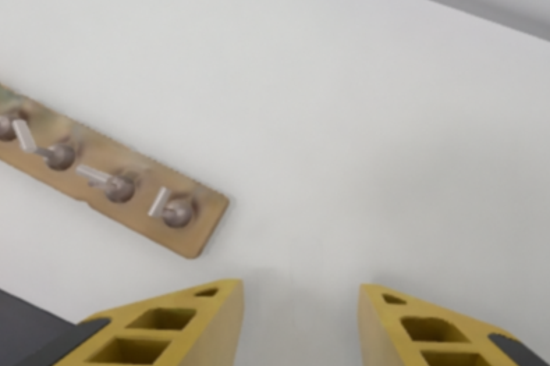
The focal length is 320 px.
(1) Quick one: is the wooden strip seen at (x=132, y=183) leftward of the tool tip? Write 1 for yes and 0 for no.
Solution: 1
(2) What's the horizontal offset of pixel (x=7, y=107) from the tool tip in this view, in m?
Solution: 0.105m left
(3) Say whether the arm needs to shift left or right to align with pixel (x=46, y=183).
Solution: left
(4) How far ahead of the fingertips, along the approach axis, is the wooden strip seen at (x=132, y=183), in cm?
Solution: 2.4cm
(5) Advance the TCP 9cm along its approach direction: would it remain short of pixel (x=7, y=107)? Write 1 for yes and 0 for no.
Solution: 0
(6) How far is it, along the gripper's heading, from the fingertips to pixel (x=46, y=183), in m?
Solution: 0.024m
